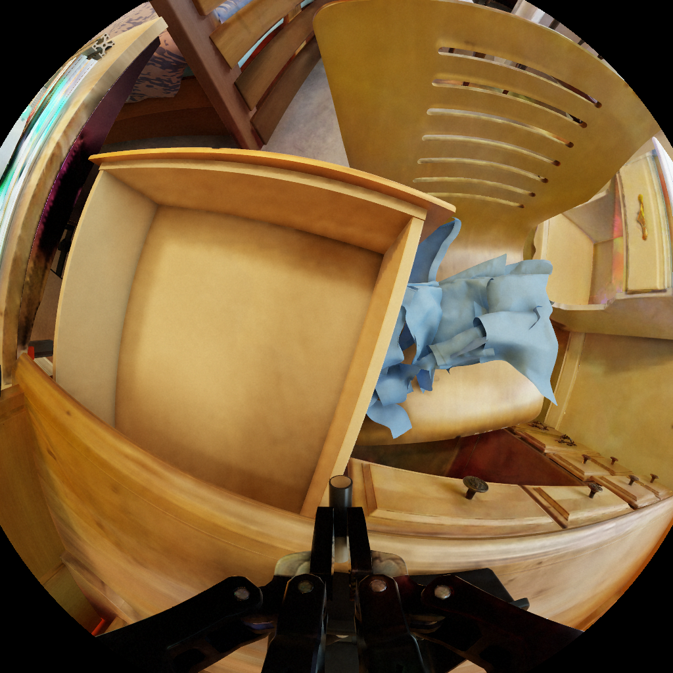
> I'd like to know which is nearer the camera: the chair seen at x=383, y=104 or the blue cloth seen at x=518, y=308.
the chair
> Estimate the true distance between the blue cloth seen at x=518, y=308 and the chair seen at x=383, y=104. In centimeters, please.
approximately 31.9 cm
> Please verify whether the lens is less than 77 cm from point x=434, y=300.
yes
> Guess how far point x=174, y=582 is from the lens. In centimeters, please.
approximately 13.3 cm
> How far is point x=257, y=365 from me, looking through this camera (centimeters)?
approximately 28.9 cm
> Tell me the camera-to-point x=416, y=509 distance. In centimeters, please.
approximately 19.1 cm
